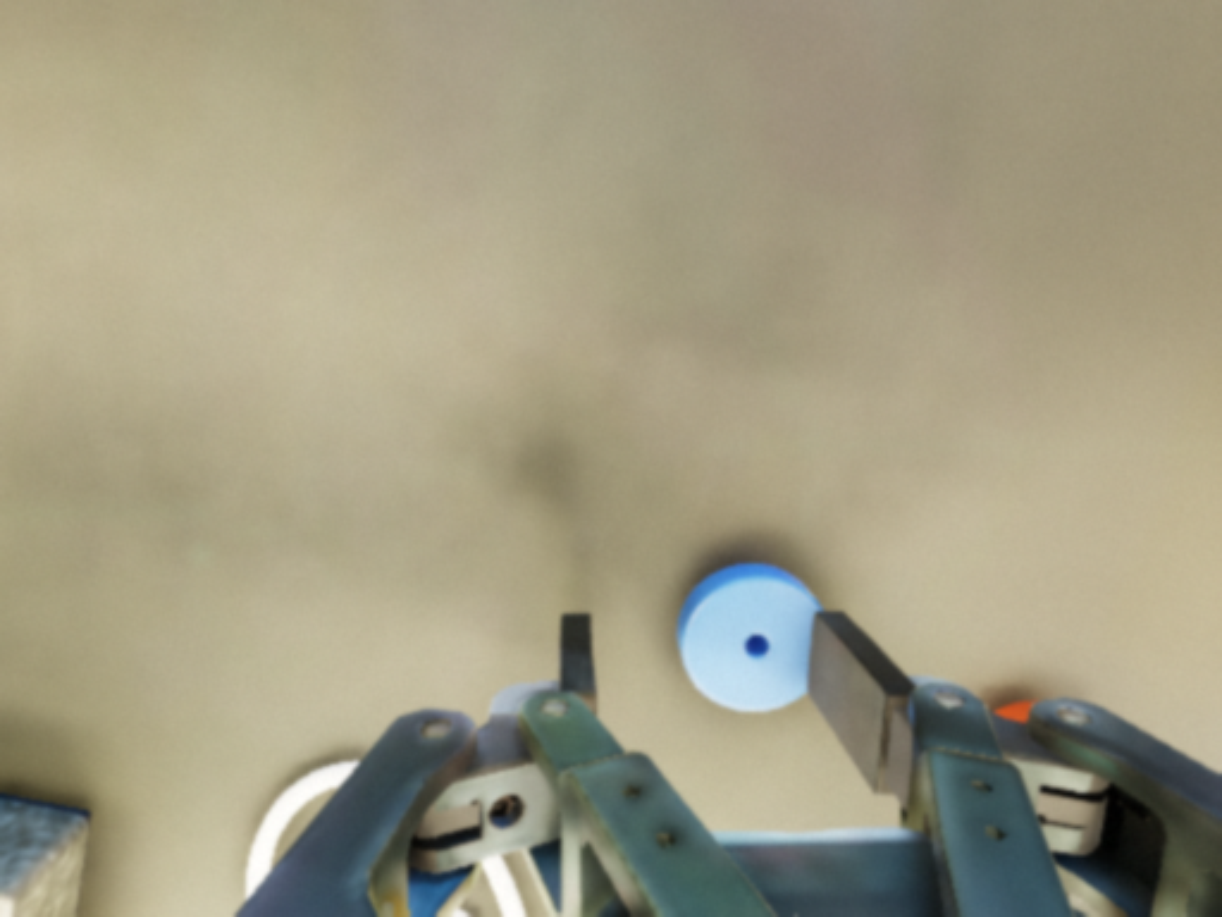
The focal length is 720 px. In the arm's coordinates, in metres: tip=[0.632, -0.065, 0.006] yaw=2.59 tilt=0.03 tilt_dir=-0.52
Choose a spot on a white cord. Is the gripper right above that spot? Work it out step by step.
White cord: pixel (321, 777)
Spot straight below the gripper: (693, 627)
Gap right in the picture ≈ -0.091 m
Gap up in the picture ≈ -0.039 m
Picture right, in the arm's axes = (cos(yaw), sin(yaw)) = (cos(2.59), sin(2.59)) = (-0.852, 0.524)
Picture up, in the arm's axes = (-sin(yaw), cos(yaw)) = (-0.524, -0.852)
Move = gap right · picture right + gap up · picture up = -0.091 · (-0.852, 0.524) + (-0.039) · (-0.524, -0.852) = (0.098, -0.014) m
New position = tip + move = (0.632, -0.065) + (0.098, -0.014) = (0.730, -0.079) m
Distance to move = √(0.098² + (-0.014)²) = 0.099 m
Lined up (within 0.02 m)? 0.099 ≥ 0.02, so no
